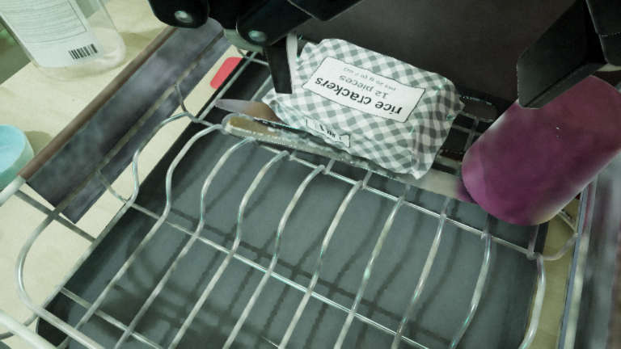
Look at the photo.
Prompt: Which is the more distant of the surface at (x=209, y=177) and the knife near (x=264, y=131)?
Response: the knife near (x=264, y=131)

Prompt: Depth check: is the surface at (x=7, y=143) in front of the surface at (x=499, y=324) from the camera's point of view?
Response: no

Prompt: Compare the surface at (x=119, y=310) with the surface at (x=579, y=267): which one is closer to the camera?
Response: the surface at (x=579, y=267)

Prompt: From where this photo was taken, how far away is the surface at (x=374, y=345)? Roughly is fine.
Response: approx. 27 centimeters

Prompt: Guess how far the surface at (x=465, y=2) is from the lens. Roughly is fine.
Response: approx. 27 centimeters

